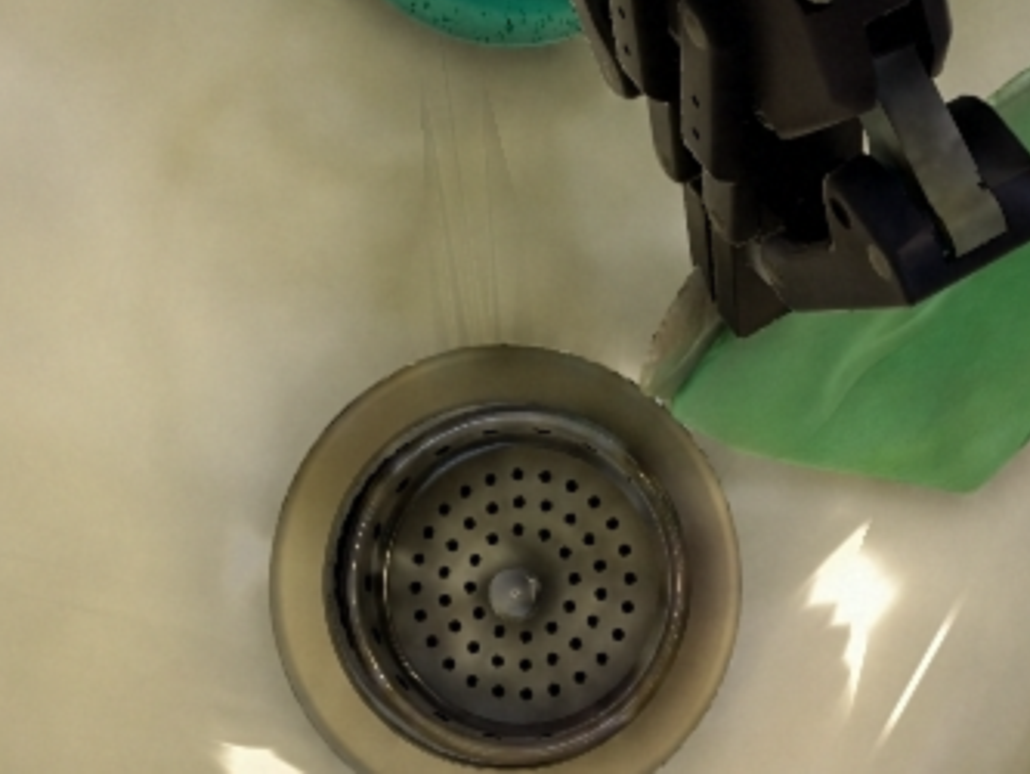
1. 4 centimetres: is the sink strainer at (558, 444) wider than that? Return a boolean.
true
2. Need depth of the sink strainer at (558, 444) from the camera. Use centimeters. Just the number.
50.0
